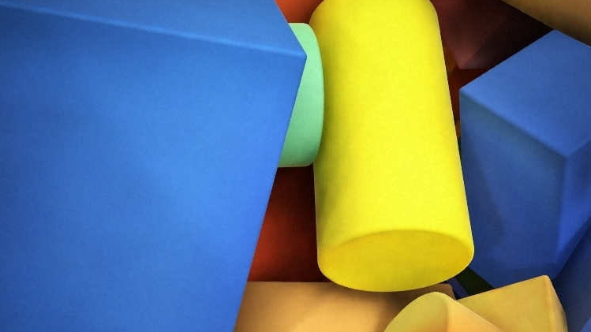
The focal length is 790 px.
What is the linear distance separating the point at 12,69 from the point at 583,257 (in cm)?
14.4

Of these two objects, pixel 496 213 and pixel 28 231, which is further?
pixel 496 213

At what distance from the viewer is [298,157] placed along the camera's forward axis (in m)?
0.197

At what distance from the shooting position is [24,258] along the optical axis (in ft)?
0.498

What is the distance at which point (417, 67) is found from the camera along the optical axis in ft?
0.649

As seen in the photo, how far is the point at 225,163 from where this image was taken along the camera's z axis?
15.1 centimetres

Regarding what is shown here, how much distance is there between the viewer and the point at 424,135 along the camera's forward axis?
0.187m

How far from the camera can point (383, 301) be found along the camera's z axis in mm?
210

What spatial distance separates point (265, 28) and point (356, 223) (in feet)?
0.166

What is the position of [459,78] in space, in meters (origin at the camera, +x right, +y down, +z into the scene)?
(0.059, -0.031, 0.284)

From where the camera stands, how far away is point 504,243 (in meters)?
0.227

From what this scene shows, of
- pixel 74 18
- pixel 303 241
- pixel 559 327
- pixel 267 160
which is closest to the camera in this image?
pixel 74 18

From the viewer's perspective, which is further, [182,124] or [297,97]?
[297,97]

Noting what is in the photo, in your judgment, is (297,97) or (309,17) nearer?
(297,97)

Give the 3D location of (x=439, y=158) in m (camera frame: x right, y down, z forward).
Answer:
(0.034, -0.002, 0.185)

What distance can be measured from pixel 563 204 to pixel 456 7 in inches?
3.14

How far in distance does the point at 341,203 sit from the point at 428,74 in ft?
0.138

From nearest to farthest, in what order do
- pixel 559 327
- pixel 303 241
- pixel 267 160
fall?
pixel 267 160, pixel 559 327, pixel 303 241

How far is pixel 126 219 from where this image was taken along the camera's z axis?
0.499 feet

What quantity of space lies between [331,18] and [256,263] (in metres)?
0.069

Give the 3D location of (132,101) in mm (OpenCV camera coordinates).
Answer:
(-29, -11, 141)

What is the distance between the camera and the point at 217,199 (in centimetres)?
15.4
